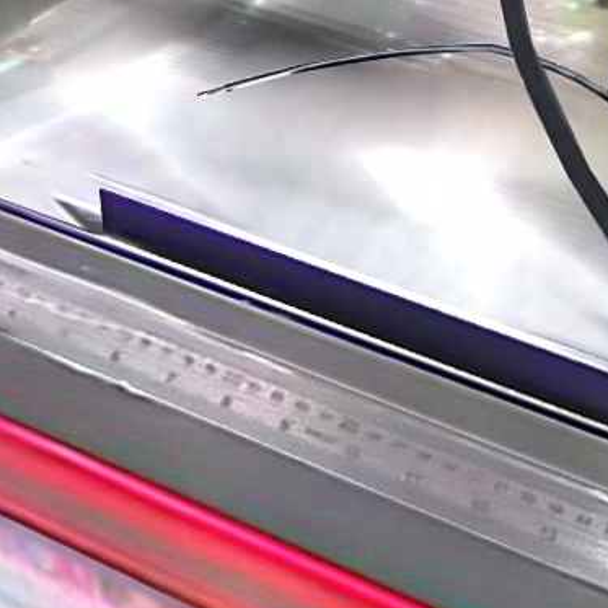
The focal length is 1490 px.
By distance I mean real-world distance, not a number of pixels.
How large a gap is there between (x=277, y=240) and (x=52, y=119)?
0.455ft

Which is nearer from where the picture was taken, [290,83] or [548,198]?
[548,198]

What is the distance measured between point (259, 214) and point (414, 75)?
0.130 meters

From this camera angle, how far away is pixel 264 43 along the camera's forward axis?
0.727m

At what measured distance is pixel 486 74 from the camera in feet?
2.283

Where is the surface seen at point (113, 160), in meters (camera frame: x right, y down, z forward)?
(-0.082, -0.061, 0.647)

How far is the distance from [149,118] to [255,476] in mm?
207

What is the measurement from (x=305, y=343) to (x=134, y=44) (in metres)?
0.246

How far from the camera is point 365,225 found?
607 millimetres

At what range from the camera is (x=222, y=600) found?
563 millimetres

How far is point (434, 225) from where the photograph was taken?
1.994ft

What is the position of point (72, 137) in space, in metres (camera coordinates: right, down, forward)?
(-0.101, -0.073, 0.662)

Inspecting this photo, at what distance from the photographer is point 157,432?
0.557m

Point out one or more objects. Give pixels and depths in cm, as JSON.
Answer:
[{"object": "cable", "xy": [449, 49], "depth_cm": 58.3}]

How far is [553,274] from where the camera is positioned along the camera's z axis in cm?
58.1

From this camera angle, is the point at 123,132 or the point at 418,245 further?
the point at 123,132

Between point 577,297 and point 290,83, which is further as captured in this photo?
point 290,83

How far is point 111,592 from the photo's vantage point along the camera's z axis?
2.089ft
